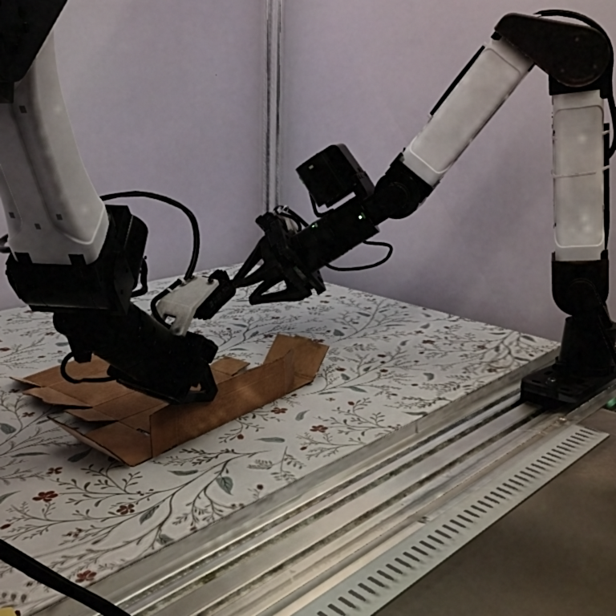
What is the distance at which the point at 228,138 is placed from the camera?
1.458m

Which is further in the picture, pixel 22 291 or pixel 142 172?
pixel 142 172

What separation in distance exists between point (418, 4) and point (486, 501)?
903mm

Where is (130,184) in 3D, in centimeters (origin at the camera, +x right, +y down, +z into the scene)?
(-31.8, -22.2, 132.1)

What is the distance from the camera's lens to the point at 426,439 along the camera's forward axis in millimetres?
837

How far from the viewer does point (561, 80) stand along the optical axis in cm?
80.5

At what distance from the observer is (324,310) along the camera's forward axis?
123.1cm

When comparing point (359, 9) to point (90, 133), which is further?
point (359, 9)

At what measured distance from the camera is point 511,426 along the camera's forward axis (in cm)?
82.3

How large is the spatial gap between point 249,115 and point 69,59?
1.308 feet

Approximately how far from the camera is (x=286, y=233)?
970 millimetres

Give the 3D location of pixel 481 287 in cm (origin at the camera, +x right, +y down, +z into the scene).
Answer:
(29.9, -3.5, 127.1)

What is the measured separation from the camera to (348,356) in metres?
1.023

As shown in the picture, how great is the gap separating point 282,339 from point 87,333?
395mm

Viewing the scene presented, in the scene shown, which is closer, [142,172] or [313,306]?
[313,306]

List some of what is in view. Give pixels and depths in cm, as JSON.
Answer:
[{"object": "brown cardboard box", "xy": [117, 441], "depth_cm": 75.8}]

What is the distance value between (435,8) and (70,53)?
60.1 cm

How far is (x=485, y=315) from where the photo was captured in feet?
4.187
